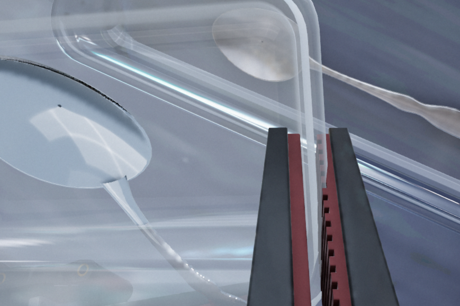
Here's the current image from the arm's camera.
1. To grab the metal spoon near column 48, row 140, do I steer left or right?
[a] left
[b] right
a
